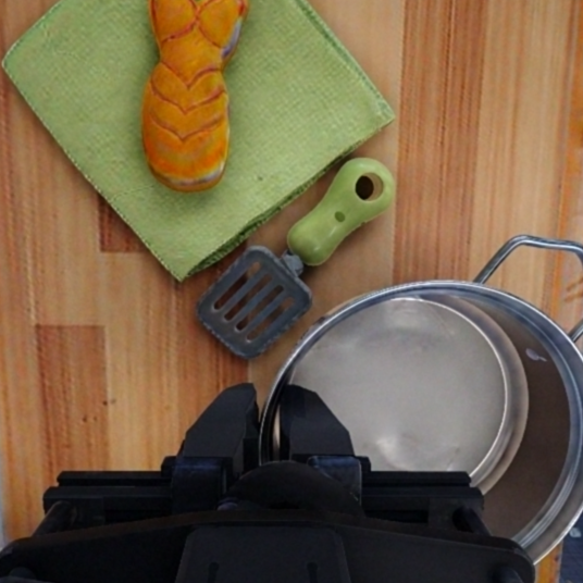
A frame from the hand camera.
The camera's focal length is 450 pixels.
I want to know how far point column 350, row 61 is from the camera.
It's 16.4 cm away.

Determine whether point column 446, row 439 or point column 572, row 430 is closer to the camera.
Point column 572, row 430 is closer to the camera.

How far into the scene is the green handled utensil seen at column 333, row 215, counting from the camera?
Close to 16.5 cm.

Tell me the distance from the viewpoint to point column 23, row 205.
It's roughly 17.6 cm from the lens.

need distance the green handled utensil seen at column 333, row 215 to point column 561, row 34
Approximately 11.2 cm.

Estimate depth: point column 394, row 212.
The depth is 18.1 cm.

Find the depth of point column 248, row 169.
It's about 16.9 cm away.

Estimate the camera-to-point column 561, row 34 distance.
I'd say 17.1 cm.

